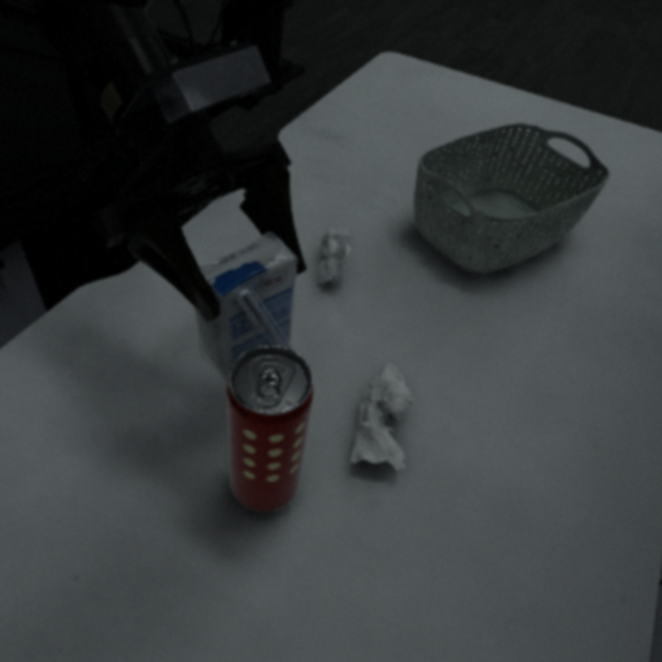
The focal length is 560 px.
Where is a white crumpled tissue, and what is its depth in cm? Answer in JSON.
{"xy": [371, 436], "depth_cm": 47.7}
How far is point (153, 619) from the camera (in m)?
0.394
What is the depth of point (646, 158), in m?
0.876
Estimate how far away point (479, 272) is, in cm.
65.7
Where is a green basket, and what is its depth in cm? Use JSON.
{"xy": [510, 215], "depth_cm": 74.1}
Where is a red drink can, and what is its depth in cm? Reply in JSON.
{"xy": [254, 460], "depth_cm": 38.3}
